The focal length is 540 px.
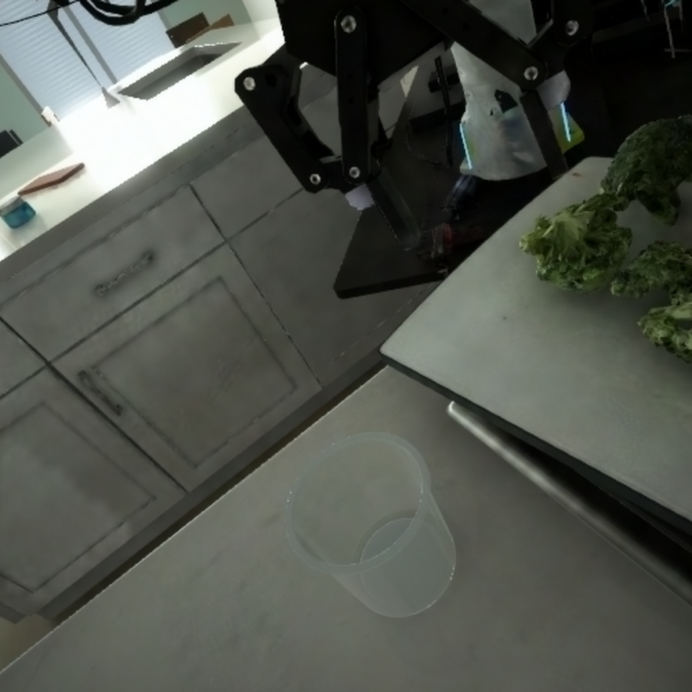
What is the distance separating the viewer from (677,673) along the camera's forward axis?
0.680 ft

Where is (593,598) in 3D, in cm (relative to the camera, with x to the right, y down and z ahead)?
(10.8, 11.0, 23.6)

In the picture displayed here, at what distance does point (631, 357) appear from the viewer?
250mm

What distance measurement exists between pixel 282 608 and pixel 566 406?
18.3 cm

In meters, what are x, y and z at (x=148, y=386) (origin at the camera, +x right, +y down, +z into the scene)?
(-0.504, 0.102, 1.376)

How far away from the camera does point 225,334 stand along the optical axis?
142.4 centimetres

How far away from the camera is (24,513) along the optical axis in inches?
53.21

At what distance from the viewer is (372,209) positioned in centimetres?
103.9

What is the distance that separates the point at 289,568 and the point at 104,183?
44.54 inches

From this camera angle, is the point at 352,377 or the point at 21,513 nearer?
the point at 21,513

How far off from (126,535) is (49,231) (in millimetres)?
872

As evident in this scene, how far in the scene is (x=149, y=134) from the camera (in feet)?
4.514

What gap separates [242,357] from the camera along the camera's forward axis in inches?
58.12

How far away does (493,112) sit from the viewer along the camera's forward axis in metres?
0.757

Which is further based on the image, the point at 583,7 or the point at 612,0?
the point at 612,0

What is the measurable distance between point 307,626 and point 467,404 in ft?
0.465

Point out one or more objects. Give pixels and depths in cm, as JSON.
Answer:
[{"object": "broccoli floret", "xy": [569, 253], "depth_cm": 28.6}, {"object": "small clear container", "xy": [388, 517], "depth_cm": 30.6}, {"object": "green vegetables", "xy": [669, 141], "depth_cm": 28.1}]

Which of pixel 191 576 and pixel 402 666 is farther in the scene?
pixel 191 576
